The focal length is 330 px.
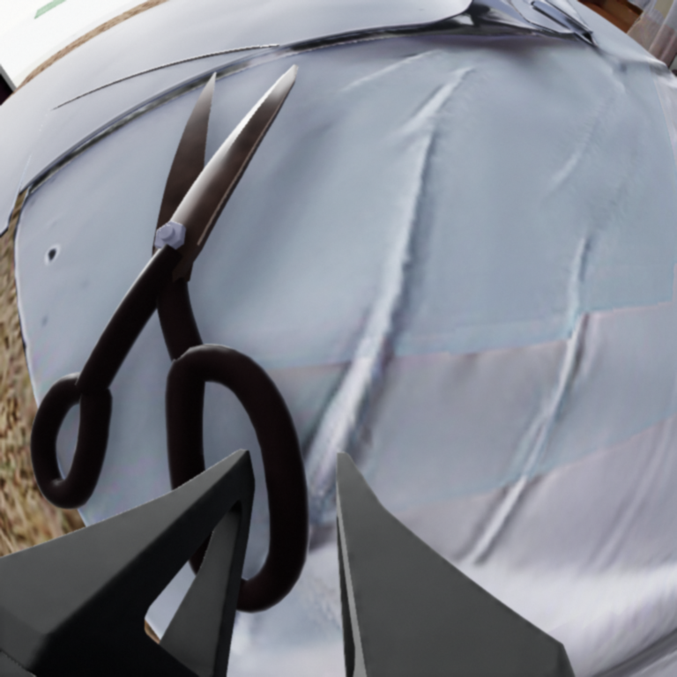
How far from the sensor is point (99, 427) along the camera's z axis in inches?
3.65

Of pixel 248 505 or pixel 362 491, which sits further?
pixel 248 505

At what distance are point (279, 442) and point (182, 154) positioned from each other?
0.13 meters

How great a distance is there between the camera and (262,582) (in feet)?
0.26

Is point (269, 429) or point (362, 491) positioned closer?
point (362, 491)

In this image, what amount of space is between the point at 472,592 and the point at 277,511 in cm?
6.8

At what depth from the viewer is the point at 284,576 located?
8.0cm

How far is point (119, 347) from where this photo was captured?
0.321 ft

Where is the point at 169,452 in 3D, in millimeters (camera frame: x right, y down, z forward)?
(-52, 35, 90)

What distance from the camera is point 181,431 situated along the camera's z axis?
9.0 cm

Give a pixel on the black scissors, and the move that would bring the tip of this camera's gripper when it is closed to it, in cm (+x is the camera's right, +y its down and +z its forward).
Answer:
(162,286), offset (-4.8, -5.5, 1.3)

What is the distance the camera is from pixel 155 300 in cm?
10.4

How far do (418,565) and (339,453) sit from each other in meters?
0.05

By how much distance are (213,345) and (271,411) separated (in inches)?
1.09

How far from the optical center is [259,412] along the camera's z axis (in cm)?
9.2

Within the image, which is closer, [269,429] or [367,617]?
[367,617]

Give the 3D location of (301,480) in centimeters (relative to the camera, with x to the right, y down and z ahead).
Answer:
(-1.0, 4.1, 9.0)

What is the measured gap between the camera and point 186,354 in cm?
9.6
